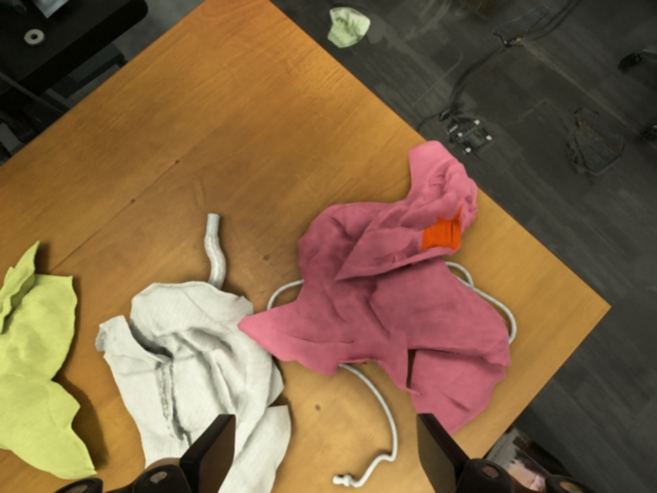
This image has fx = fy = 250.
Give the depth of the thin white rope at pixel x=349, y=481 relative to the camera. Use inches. It's 9 in away.
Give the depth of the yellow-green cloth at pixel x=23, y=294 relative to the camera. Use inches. It's 10 in away.
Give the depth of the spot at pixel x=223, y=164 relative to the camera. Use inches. It's 11 in away.
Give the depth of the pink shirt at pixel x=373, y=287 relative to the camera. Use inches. It's 9 in away.
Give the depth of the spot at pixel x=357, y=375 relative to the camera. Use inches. It's 10 in away.
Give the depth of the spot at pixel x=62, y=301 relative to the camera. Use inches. It's 10 in away.
